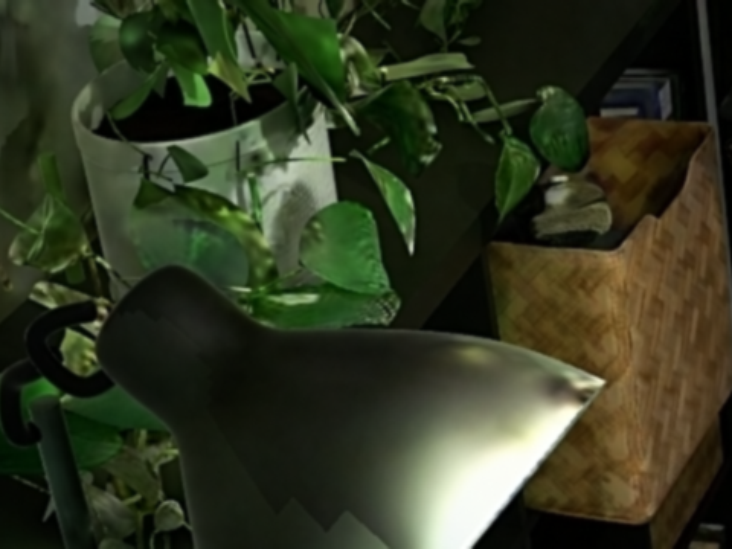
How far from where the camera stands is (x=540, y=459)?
1.515 meters

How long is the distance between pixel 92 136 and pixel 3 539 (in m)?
0.420

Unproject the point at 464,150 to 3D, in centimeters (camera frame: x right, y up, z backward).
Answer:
(10.4, 13.1, -222.5)

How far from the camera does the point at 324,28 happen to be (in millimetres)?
1812

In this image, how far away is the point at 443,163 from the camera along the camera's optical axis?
2.202m

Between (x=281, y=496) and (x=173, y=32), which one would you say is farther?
(x=173, y=32)

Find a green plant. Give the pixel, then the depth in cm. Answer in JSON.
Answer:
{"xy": [160, 160], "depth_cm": 183.8}

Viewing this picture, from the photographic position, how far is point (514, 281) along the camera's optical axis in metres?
2.134

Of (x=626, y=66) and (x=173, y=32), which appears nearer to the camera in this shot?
(x=173, y=32)

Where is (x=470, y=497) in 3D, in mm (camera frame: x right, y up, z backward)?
(62, -132, -1241)

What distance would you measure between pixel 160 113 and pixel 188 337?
609 millimetres

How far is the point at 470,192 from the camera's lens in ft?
6.981

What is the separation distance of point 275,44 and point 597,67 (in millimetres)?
603

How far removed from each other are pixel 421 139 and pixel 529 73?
1.223 feet

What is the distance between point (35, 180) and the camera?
2.098 m

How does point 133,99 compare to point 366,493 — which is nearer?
point 366,493

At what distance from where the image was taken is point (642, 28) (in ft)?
8.185

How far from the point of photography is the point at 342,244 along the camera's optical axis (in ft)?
5.801
